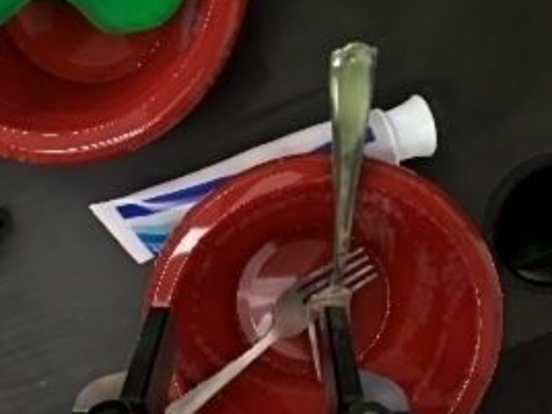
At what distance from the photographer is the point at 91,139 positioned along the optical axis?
195mm

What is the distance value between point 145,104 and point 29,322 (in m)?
0.16

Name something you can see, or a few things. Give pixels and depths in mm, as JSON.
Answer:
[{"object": "fork", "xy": [353, 64], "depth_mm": 165}]

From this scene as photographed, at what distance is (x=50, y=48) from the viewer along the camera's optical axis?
0.788ft

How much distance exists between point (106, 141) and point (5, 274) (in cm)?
12.4

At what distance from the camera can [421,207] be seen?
0.20 metres

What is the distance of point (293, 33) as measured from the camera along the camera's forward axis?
24.4 centimetres

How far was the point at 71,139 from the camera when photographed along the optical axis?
19.5cm

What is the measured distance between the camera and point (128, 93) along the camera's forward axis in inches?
8.60

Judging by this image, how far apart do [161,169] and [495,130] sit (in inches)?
7.44

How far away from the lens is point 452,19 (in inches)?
9.67

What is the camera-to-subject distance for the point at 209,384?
0.703 ft

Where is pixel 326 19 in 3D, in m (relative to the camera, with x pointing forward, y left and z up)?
(0.244, -0.026, 0.099)

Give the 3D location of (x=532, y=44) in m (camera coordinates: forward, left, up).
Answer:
(0.248, -0.139, 0.088)

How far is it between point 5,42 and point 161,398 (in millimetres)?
209
